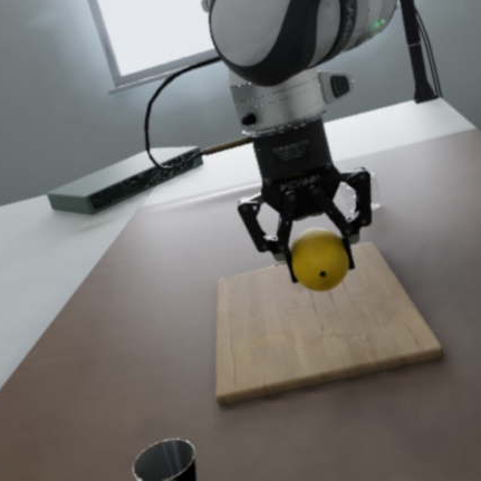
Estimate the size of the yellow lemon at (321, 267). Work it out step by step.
Actual size ≈ 7.2 cm
Edge pixels: (305, 230), (331, 288)
Apparent size = sqrt((331 - 305)^2 + (288 - 230)^2) = 64 px
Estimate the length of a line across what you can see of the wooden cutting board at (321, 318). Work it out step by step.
Actual size ≈ 23.8 cm
Edge pixels: (216, 341), (410, 299)
Apparent size = sqrt((410 - 216)^2 + (341 - 299)^2) = 198 px
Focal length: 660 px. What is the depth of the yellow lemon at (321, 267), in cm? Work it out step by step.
Distance from the camera = focal length * actual size / apparent size = 660 * 7.2 / 64 = 74.2 cm
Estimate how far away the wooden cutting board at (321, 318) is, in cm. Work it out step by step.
Distance from the camera = focal length * actual size / apparent size = 660 * 23.8 / 198 = 79.3 cm
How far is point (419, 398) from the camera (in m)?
0.630
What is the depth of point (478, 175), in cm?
114.9
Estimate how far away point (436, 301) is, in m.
0.790
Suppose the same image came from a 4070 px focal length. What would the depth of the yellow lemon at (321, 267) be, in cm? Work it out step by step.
Distance from the camera = focal length * actual size / apparent size = 4070 * 7.2 / 64 = 457.9 cm
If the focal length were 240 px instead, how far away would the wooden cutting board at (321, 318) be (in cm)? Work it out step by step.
Distance from the camera = focal length * actual size / apparent size = 240 * 23.8 / 198 = 28.8 cm
